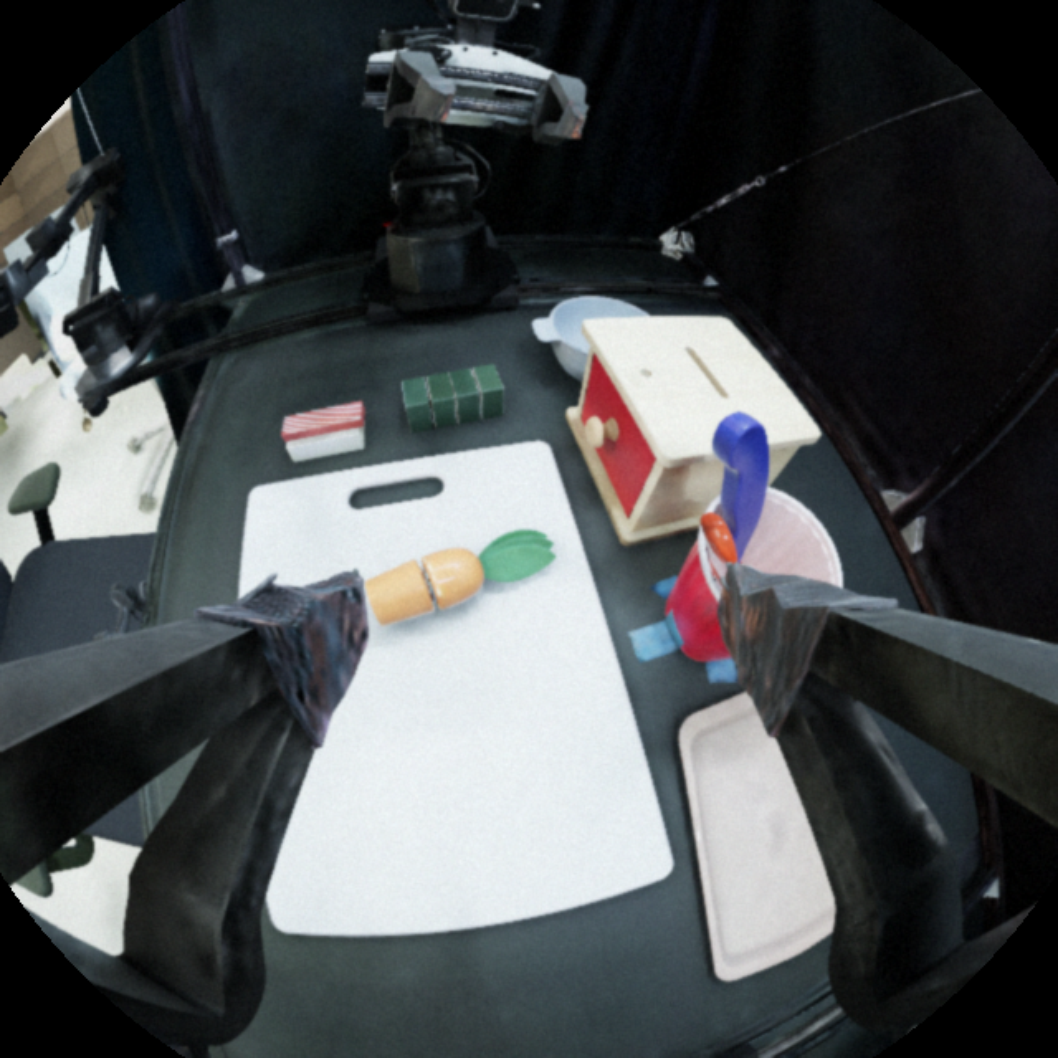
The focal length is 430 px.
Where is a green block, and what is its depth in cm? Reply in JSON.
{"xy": [443, 400], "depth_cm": 36.1}
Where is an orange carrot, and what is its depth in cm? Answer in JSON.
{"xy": [455, 569], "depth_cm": 27.4}
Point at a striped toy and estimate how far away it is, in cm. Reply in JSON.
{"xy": [347, 420], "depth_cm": 34.7}
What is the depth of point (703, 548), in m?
0.214
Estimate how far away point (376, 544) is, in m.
0.320
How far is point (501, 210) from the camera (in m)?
0.572
